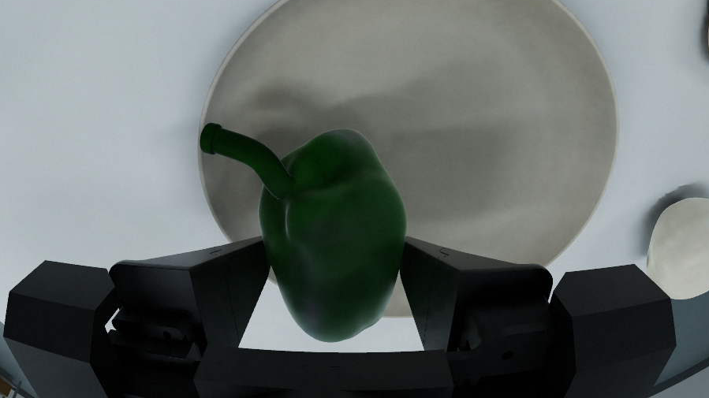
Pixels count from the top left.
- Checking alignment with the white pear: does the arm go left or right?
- right
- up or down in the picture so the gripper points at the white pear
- down
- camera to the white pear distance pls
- about 0.188 meters
